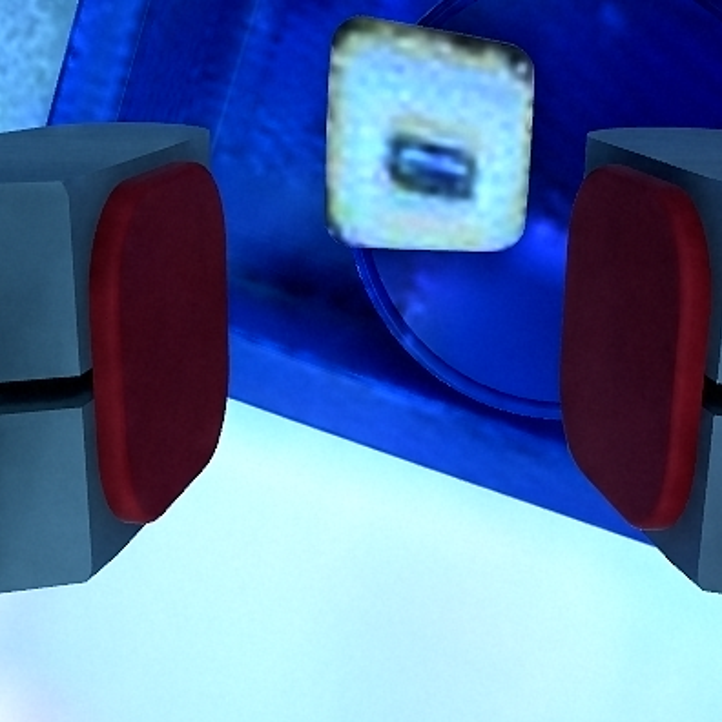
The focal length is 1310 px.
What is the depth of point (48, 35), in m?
0.22
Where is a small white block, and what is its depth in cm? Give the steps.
Pixel: (427, 90)
Endpoints: (423, 249), (433, 27)
Size in pixels = sqrt((433 - 423)^2 + (249 - 27)^2) = 222 px
True size: about 3.0 cm
Depth = focal length * true size / size in pixels = 1310 * 3.0 / 222 = 17.7 cm
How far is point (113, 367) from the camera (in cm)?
10.8
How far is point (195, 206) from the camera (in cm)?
12.4
